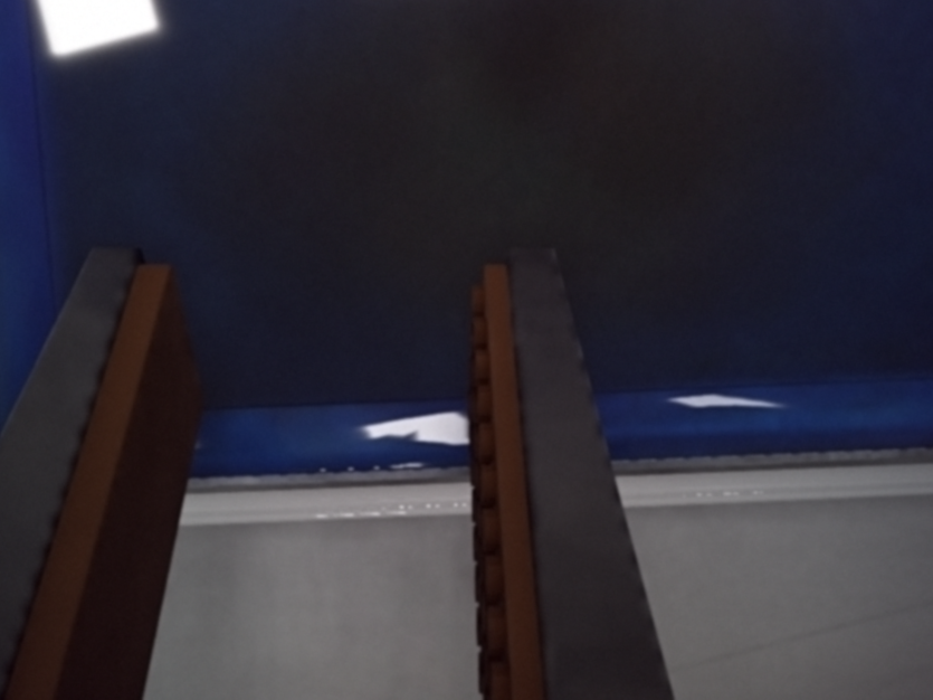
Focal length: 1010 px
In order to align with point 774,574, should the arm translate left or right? right
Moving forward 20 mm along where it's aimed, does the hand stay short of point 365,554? No.
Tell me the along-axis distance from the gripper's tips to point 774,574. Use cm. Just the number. 0.7
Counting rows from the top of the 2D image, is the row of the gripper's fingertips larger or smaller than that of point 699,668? Smaller.
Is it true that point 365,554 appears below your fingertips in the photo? Yes.
